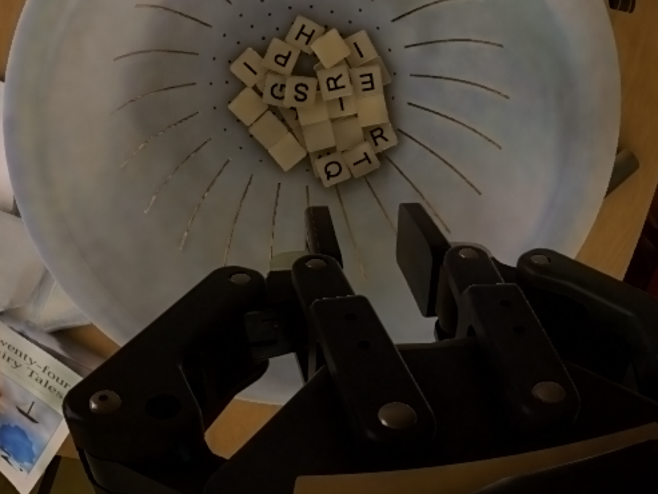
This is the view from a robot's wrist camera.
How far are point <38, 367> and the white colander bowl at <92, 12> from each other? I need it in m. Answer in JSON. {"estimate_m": 0.338}
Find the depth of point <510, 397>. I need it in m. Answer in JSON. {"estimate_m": 0.081}
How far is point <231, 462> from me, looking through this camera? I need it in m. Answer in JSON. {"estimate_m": 0.076}
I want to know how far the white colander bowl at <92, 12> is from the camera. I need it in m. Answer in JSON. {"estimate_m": 0.173}
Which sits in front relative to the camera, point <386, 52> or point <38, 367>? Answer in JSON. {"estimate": "point <386, 52>"}
